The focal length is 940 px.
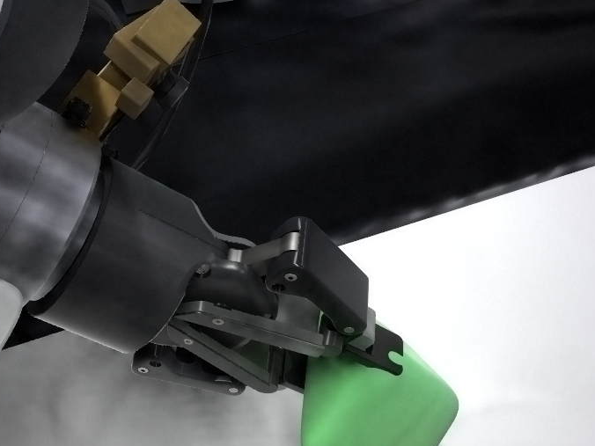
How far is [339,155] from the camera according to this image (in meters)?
0.653

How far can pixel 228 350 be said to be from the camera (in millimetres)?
448

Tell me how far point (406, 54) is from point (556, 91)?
114 millimetres

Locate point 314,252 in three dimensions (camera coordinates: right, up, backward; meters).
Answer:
(0.007, -0.013, -0.393)

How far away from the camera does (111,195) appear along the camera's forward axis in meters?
0.378

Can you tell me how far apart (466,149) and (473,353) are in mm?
172

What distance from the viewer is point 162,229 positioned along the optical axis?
0.387 m

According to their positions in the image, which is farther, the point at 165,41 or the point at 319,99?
the point at 319,99

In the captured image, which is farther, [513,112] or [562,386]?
[513,112]

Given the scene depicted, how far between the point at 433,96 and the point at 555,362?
0.685ft

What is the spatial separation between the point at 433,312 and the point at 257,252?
25.0 cm

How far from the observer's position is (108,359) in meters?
0.613

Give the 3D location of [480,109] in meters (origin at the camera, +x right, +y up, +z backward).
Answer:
(0.131, 0.082, -0.676)

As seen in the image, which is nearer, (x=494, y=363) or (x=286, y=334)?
(x=286, y=334)

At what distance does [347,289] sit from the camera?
0.409 metres

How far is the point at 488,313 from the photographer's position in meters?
0.620

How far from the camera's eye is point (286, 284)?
1.290 feet
